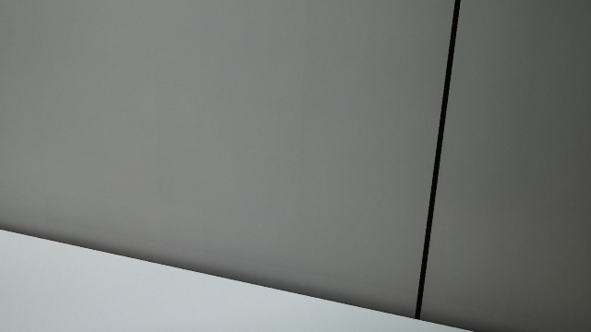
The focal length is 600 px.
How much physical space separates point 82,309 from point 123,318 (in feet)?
0.142

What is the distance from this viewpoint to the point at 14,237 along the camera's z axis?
68.9cm

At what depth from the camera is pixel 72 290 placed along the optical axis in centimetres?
59.2

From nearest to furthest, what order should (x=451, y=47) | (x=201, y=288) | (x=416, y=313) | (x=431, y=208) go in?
(x=451, y=47), (x=431, y=208), (x=416, y=313), (x=201, y=288)

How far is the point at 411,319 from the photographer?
0.565 meters

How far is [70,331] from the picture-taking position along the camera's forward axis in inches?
20.90

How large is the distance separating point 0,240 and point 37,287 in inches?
4.86

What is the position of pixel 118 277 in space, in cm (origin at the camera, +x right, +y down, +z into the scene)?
(-18.3, 11.5, 61.7)

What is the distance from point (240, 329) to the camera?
542 mm

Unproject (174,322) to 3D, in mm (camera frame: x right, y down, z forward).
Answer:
(-111, 144, 549)

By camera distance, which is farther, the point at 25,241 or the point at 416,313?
the point at 25,241

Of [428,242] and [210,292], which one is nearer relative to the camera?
[428,242]

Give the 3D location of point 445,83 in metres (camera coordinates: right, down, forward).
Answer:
(0.123, -0.068, 0.490)

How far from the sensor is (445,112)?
498 millimetres

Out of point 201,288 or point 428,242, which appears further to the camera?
point 201,288

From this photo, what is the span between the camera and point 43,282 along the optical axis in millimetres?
603

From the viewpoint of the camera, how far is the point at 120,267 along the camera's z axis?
635 millimetres

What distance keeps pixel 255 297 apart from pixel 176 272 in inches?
3.75

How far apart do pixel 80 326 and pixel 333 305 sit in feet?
0.771

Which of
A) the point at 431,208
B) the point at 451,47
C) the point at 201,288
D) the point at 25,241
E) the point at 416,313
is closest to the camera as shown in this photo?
the point at 451,47

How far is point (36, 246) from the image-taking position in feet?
2.201

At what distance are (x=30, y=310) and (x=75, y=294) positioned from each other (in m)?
0.043

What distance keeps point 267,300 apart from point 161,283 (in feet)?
0.367
